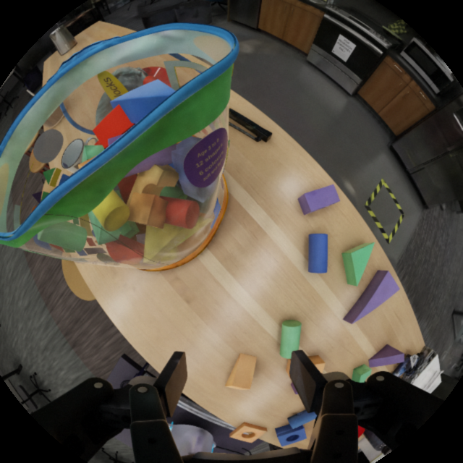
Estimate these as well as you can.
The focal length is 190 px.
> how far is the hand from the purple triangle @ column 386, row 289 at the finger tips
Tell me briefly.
41.5 cm away.
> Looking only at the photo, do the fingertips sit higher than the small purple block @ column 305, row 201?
No.
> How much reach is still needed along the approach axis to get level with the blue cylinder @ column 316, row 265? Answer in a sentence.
That'd be 21.9 cm.
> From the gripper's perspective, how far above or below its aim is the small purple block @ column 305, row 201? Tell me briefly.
Estimate: 16.9 cm up.
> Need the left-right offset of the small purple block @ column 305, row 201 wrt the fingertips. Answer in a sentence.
It comes to 13.8 cm to the right.
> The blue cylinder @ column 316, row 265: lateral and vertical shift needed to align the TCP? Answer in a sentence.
The offset is 15.3 cm to the right and 4.6 cm up.
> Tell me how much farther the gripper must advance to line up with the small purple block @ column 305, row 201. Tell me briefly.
Looks like 22.1 cm.
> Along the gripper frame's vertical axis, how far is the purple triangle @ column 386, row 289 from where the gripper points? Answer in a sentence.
The gripper's vertical error to the purple triangle @ column 386, row 289, expressed in its own frame, is 2.4 cm down.
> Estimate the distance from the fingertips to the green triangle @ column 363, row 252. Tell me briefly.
Estimated at 35.4 cm.
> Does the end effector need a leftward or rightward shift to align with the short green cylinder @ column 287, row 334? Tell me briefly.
Right for the short green cylinder @ column 287, row 334.
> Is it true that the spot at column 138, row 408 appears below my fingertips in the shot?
Yes.
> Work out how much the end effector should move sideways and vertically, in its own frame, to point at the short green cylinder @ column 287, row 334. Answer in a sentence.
The in-plane displacement from the gripper axis to the short green cylinder @ column 287, row 334 amounts to 10.1 cm to the right and 8.5 cm down.
